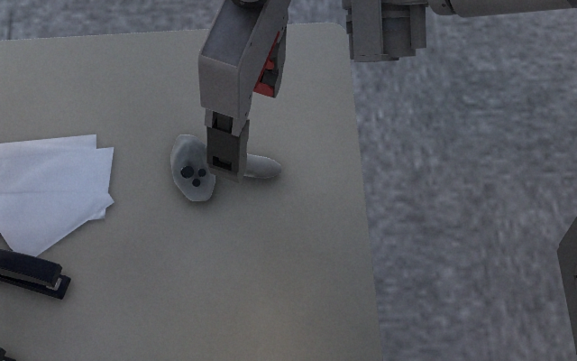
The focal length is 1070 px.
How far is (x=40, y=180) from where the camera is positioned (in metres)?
1.44

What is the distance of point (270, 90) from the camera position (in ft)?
4.40

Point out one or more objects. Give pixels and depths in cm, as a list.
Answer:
- dark stapler (22, 269): 132.5 cm
- grey game controller (185, 151): 142.3 cm

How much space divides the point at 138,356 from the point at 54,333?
11.1 centimetres

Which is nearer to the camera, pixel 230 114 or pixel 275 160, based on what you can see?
pixel 230 114

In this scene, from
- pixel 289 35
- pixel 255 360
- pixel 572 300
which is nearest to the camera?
pixel 572 300

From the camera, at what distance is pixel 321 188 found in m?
1.44

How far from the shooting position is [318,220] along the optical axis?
142.0 cm

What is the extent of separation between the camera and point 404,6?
1.15m

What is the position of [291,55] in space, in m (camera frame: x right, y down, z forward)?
(0.005, -0.180, 1.533)

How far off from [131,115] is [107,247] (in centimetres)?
20.0

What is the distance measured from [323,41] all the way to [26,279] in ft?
1.77

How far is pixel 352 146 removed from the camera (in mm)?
1470

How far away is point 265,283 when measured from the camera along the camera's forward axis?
4.526 ft

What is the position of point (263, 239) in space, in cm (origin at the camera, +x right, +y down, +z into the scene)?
(-3.3, 7.8, 140.7)

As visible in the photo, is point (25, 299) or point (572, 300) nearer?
point (572, 300)

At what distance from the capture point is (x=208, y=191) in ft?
4.65

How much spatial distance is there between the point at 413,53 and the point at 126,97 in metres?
0.49
